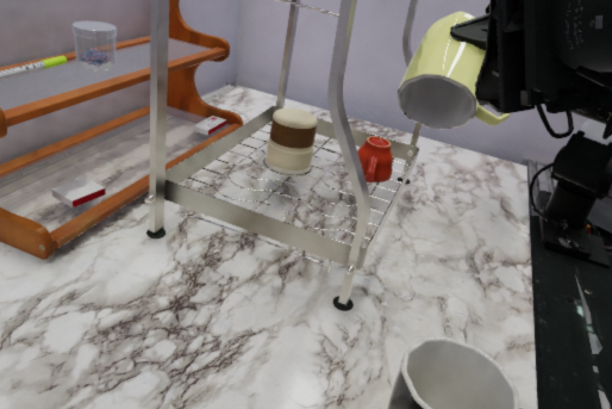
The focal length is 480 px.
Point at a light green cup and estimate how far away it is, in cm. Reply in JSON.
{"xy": [447, 94], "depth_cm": 56.4}
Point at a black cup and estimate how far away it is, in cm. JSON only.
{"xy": [468, 401], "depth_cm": 39.6}
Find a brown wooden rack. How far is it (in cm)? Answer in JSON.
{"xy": [18, 192], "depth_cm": 64.2}
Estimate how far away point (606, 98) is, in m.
0.297
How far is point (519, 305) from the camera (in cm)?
62.5
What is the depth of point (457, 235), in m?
0.755
